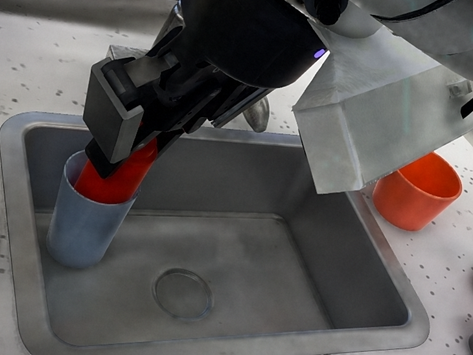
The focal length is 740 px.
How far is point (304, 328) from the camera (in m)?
0.510
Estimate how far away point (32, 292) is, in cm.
36.6
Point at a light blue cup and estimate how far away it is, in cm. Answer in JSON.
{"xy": [89, 238], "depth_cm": 45.4}
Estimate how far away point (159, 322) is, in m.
0.466
